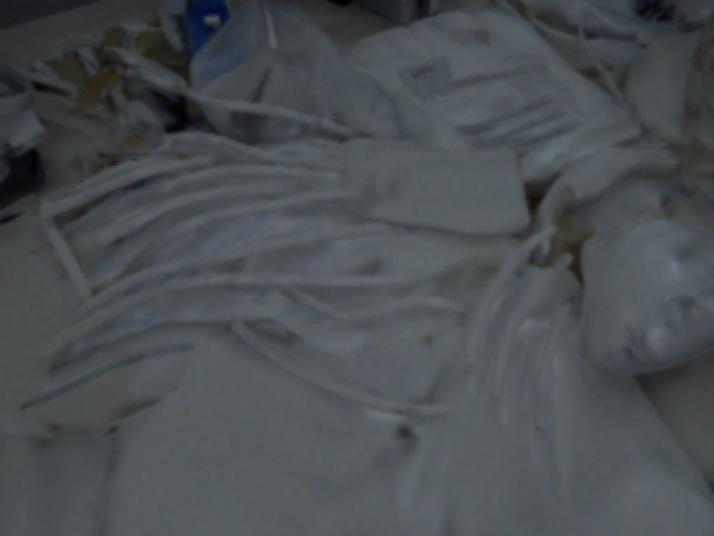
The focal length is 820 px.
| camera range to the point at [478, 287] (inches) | 44.9 |
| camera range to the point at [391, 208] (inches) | 47.2 |
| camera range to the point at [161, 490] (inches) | 37.6 |
